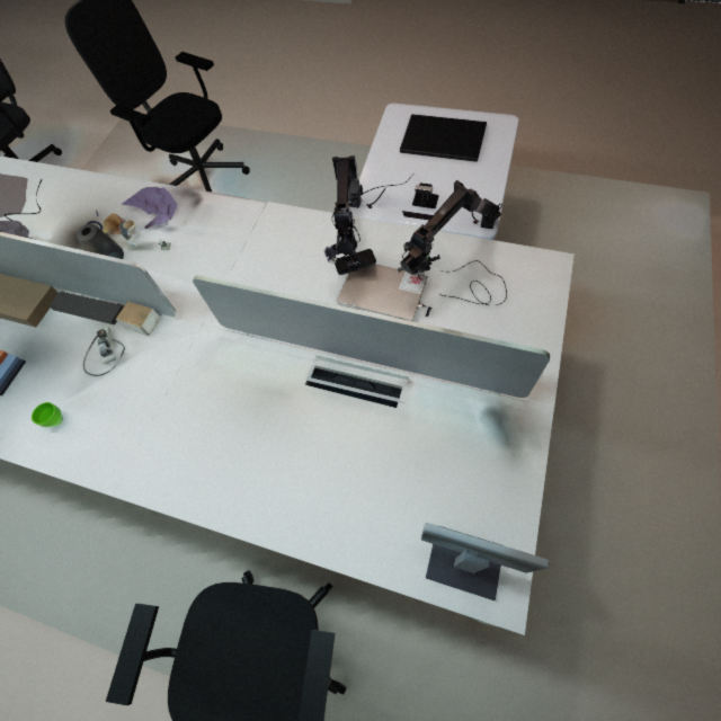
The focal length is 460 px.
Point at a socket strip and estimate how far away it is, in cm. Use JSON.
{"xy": [104, 340], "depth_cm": 184.5}
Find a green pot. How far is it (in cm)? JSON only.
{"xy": [43, 412], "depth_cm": 174.1}
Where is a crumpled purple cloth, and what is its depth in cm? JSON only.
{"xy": [161, 204], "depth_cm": 224.0}
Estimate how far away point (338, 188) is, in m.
1.671
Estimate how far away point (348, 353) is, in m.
1.731
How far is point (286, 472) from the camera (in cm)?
159.9
